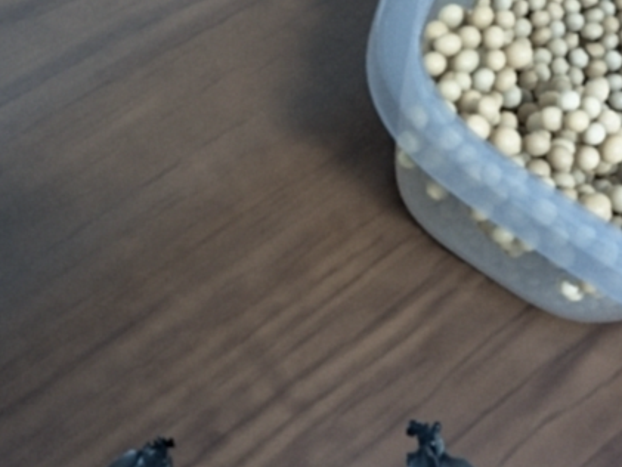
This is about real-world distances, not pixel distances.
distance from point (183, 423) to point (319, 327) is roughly 4.4 centimeters
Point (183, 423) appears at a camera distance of 20.1 centimeters.
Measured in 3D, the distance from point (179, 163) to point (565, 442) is 13.3 centimeters.
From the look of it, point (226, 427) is 20.1 centimeters from the camera.
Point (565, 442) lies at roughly 20.7 centimeters from the camera.
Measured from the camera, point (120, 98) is 23.3 centimeters away.
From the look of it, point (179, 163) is 22.7 centimeters from the camera.
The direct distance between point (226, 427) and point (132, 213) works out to 6.6 centimeters.
